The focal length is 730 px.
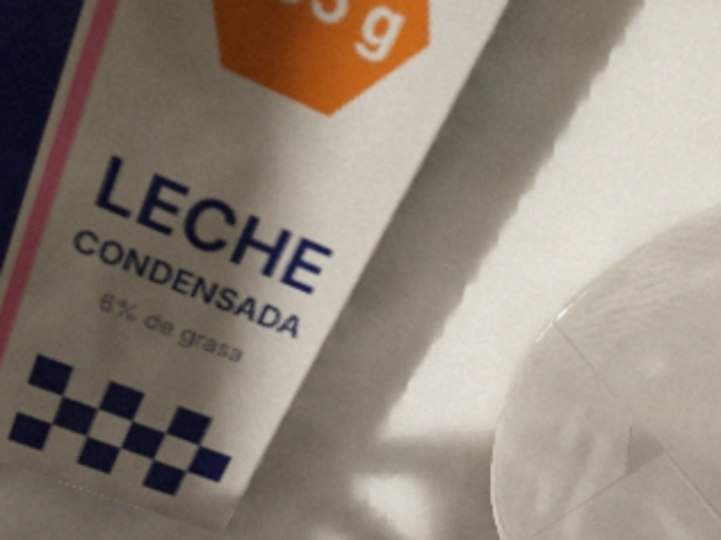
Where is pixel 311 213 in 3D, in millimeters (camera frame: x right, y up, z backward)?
(-7, 8, -108)

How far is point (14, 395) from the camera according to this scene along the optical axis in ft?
0.372

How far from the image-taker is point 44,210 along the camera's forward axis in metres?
0.103

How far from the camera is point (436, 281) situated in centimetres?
15.7

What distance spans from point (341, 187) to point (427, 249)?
0.051 metres

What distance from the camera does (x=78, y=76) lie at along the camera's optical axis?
0.097 metres

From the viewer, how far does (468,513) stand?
18.2 centimetres

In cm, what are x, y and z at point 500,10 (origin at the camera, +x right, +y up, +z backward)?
(1.8, 3.3, -10.1)

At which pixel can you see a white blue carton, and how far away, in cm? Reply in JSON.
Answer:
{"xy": [135, 304], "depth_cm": 11.0}

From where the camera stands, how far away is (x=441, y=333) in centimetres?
16.2

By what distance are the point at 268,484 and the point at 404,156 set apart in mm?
99

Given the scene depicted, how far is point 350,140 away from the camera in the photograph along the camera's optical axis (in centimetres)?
10.5

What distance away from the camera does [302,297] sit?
0.370 ft

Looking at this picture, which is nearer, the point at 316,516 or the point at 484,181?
the point at 484,181

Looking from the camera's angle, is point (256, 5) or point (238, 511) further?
point (238, 511)

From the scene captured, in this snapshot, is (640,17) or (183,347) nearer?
(183,347)

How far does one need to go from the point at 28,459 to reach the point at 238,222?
56 millimetres
